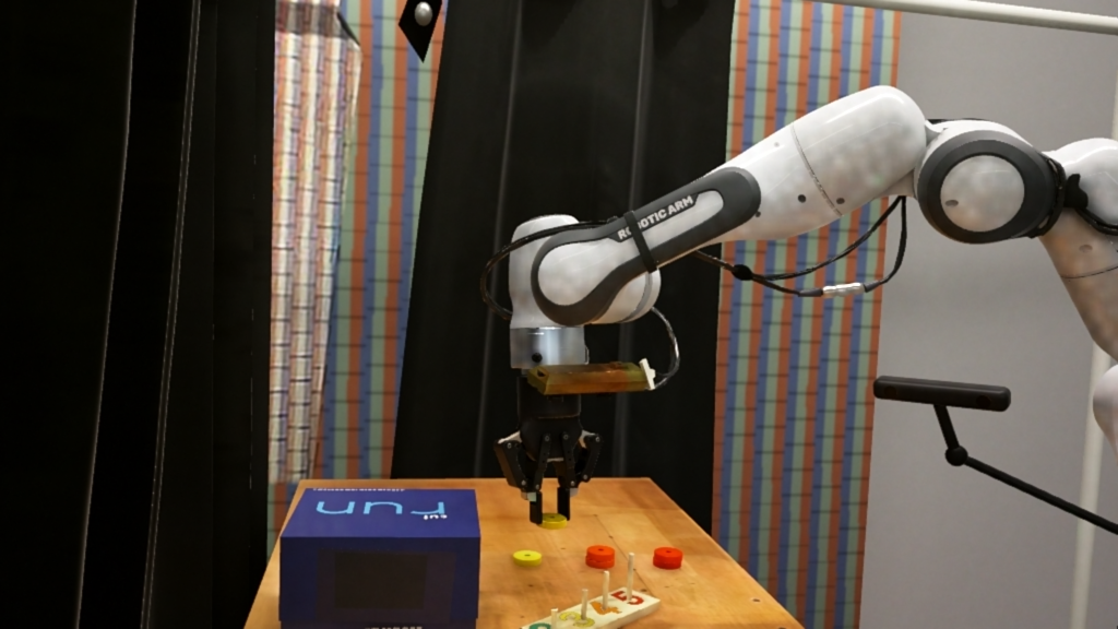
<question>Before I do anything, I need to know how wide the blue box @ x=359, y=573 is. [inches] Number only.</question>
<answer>7.5</answer>
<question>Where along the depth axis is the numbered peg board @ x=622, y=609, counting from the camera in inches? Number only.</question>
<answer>40.2</answer>
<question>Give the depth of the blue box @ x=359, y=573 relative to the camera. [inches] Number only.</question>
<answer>35.3</answer>
